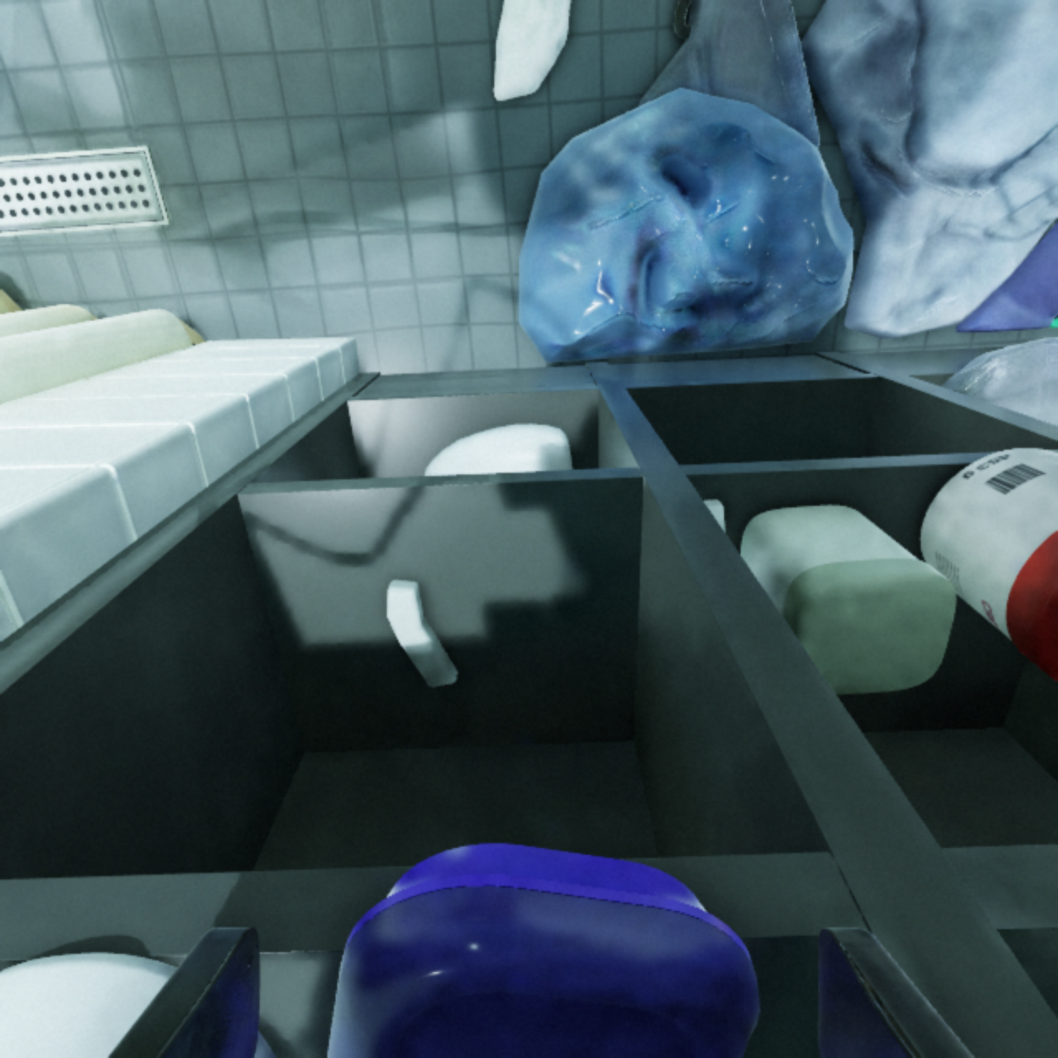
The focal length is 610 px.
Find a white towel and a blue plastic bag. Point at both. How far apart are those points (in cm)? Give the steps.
White towel: at (533, 45), depth ≈ 55.5 cm
Blue plastic bag: at (752, 275), depth ≈ 56.2 cm
Offset in the image plane ≈ 28.8 cm
Depth offset = 56.2 - 55.5 = 0.7 cm
Total distance = sqrt(offset in the image plane^2 + depth offset^2) = sqrt(28.8^2 + 0.7^2) = 28.8 cm
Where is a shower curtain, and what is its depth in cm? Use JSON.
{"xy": [37, 347], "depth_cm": 44.8}
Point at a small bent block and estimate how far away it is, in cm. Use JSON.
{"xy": [415, 630], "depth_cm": 37.0}
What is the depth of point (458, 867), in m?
0.098
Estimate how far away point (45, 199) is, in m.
0.614
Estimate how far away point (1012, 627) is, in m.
0.288
